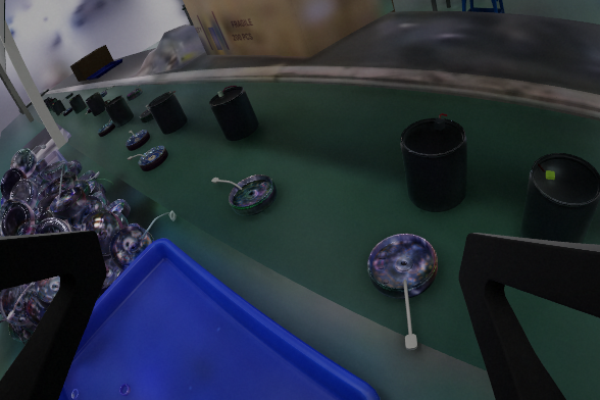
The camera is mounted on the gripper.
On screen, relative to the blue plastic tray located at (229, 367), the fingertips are higher.
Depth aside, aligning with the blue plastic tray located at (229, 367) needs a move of 63mm to the left and 196mm down.
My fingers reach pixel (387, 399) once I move 67mm to the right, 177mm down and 86mm forward.
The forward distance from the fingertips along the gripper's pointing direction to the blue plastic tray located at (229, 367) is 137mm.
